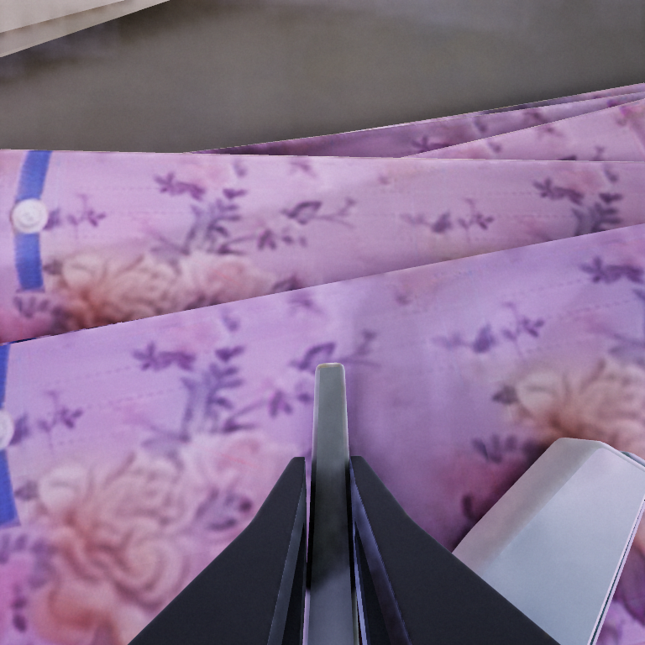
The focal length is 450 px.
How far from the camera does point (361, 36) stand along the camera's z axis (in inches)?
9.23

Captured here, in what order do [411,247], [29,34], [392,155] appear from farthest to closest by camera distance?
[29,34]
[392,155]
[411,247]

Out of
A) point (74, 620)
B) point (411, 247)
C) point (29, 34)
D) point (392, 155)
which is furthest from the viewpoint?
point (29, 34)

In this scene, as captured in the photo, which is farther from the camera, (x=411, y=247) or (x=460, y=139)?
(x=460, y=139)

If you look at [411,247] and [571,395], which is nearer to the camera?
[571,395]

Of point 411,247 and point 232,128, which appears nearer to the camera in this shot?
point 411,247

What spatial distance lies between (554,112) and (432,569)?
20.6 cm

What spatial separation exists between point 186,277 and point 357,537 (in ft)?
0.35

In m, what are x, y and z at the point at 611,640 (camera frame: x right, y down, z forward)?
(0.076, 0.084, 0.120)

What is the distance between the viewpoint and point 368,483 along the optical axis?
9.2 cm

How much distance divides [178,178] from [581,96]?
18.3 cm

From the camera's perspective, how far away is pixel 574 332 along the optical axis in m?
0.14

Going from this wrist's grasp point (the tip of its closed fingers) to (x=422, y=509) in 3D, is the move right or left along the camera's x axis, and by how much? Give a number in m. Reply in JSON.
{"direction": "right", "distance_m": 0.027}

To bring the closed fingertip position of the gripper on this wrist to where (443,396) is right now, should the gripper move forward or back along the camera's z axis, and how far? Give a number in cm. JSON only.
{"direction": "forward", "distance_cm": 2.3}

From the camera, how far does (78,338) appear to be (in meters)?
0.14

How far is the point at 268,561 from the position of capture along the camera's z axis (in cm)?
6.5

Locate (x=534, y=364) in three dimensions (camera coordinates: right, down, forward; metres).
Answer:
(0.064, 0.013, 0.138)

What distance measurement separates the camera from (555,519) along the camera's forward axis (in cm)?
10.4

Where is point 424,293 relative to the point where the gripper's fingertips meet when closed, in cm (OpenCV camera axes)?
(3.1, -4.8, 3.0)

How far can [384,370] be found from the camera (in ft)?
0.45

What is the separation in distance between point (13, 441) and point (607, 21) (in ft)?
1.03

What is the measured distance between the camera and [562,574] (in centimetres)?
10.2

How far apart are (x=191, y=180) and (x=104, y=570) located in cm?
13.0

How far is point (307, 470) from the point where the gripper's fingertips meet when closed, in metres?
0.02

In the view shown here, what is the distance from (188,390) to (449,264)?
9.1cm

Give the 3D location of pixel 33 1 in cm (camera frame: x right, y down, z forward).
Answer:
(-14.3, -15.8, 22.4)

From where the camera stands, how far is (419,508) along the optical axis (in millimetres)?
130
